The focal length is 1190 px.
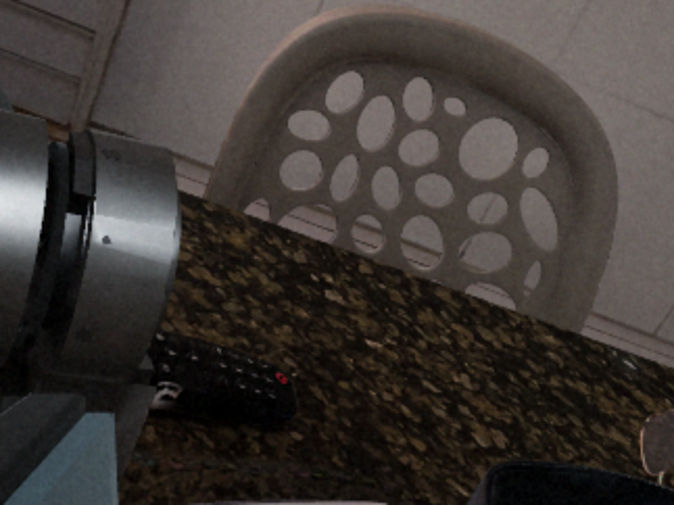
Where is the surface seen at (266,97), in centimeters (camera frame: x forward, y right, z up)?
(100.8, -5.9, 13.0)

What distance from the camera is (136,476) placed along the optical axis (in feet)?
1.981

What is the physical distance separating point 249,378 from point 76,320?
0.430 m

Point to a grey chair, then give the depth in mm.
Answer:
(295, 84), 1017 mm

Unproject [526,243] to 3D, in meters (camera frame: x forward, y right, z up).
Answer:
(1.111, 0.178, 0.009)

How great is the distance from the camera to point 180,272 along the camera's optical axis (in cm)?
74.8

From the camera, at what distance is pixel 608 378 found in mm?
840

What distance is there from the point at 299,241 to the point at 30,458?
2.461 feet

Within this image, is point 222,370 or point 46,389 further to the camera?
point 222,370

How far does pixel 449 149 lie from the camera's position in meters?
1.094

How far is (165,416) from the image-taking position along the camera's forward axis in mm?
645

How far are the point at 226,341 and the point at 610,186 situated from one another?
49.9cm

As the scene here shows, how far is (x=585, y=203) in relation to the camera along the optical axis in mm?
1088

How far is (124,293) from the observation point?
0.752ft

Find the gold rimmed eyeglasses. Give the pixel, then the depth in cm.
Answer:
(672, 443), 76.8 cm

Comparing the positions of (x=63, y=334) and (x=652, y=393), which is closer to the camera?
(x=63, y=334)

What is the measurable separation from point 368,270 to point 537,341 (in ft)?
0.432

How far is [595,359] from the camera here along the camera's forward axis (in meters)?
0.853
